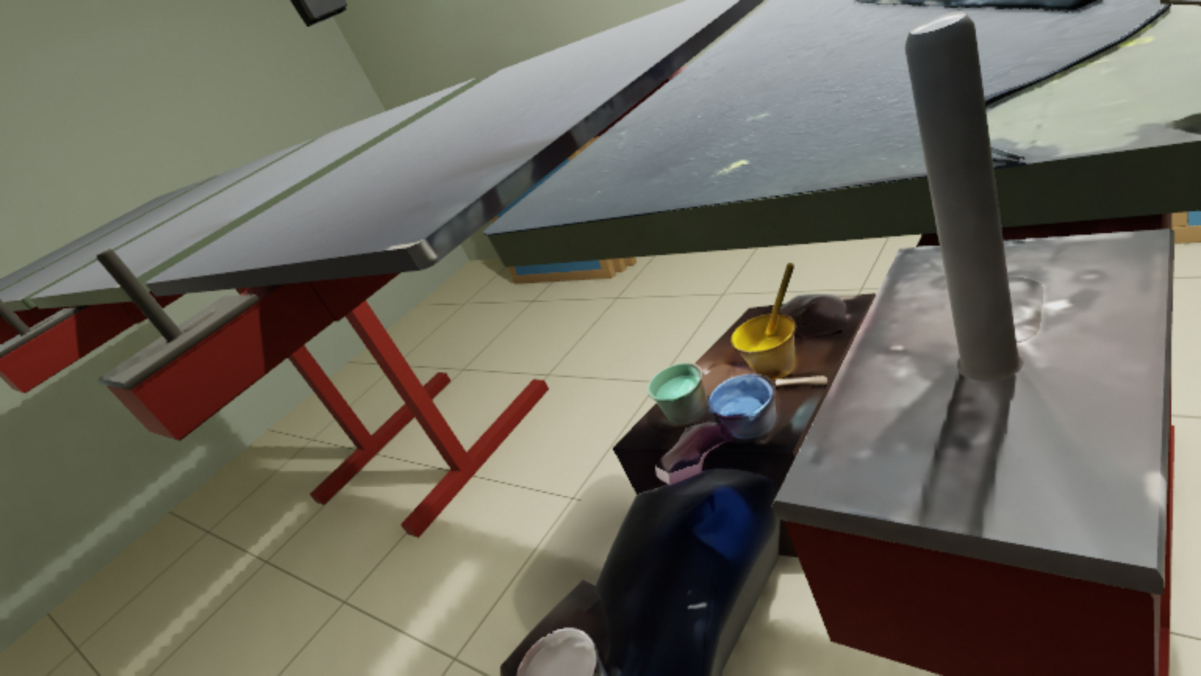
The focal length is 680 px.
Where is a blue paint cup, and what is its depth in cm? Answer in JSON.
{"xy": [749, 391], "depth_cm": 110.0}
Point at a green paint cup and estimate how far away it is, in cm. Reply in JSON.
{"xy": [673, 381], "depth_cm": 118.7}
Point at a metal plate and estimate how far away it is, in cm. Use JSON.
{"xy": [989, 449], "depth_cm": 11.5}
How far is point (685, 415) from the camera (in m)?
1.132
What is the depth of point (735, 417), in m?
1.020
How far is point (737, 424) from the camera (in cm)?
103.5
